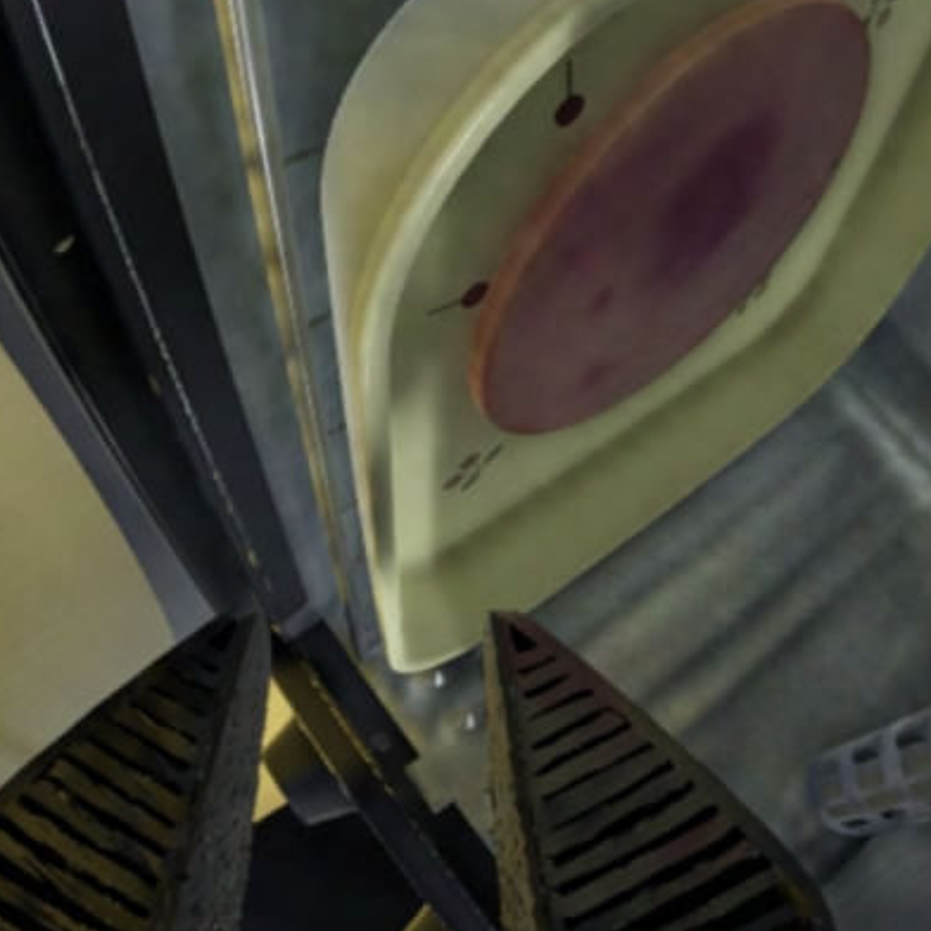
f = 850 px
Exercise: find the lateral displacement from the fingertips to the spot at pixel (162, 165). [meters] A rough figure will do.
left by 0.02

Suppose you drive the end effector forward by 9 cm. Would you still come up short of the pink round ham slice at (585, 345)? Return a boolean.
False

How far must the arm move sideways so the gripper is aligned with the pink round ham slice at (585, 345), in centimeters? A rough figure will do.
right by 3

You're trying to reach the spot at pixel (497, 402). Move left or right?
right

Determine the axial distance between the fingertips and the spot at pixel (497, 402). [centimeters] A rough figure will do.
4

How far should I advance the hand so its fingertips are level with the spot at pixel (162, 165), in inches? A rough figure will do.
1

